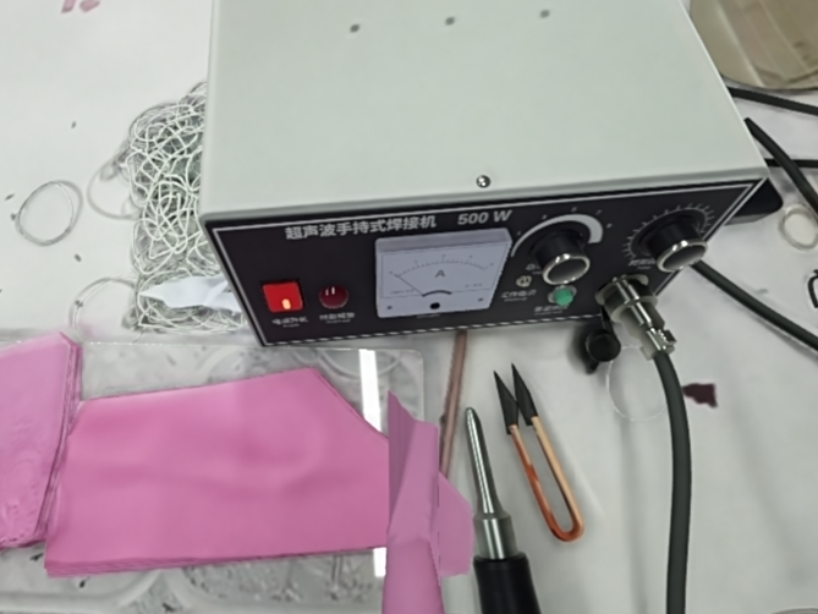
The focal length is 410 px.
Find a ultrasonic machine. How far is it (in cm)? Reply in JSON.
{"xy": [424, 83], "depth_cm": 20.7}
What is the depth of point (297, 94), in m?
0.206
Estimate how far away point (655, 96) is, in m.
0.201
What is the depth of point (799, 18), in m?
0.359
